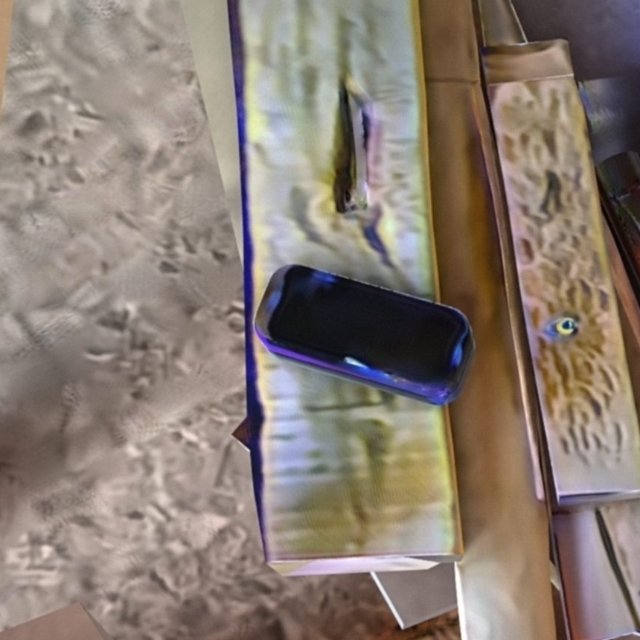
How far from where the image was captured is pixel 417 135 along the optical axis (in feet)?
3.29

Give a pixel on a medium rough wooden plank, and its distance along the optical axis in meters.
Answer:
(554, 131), 1.044 meters

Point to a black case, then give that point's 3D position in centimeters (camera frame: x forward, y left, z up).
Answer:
[413, 330], at (93.5, -5.3, -0.6)

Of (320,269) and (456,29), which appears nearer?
(320,269)

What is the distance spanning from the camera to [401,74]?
1.01 meters

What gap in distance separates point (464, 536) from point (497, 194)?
218mm

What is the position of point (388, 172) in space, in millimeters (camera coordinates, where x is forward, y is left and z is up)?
(996, -41, 89)

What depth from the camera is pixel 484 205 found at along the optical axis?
1.02 meters

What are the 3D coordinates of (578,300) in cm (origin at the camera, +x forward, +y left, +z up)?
(100.3, -15.7, 1.2)

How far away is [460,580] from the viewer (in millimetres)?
942

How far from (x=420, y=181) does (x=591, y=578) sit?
0.26 m

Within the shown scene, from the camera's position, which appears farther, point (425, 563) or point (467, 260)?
point (467, 260)

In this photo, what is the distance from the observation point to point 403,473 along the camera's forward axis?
0.94 m

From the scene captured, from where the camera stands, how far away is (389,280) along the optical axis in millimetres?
973

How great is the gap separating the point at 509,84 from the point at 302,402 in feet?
0.84

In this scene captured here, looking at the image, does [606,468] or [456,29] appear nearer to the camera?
[606,468]

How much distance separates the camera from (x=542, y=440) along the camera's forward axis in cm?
99.4

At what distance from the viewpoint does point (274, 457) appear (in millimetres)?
945

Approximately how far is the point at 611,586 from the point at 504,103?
30.9 cm
